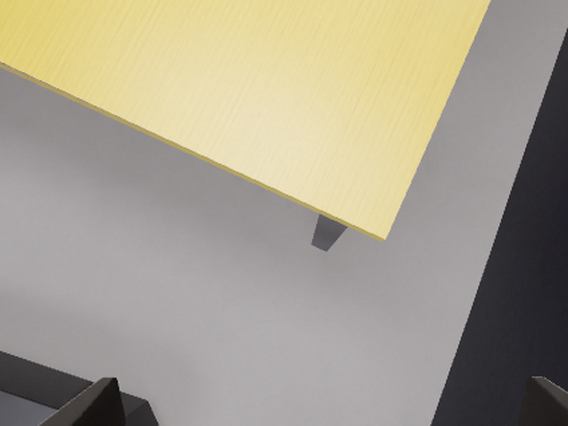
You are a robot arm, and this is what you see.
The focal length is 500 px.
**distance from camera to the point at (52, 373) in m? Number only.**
1.10

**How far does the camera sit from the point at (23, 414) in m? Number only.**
0.91

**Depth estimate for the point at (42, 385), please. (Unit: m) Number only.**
1.01

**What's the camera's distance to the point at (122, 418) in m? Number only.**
0.11

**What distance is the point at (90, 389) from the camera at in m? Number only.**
0.10

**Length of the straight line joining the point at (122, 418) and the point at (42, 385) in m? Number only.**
1.04

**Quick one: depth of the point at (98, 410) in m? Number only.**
0.10

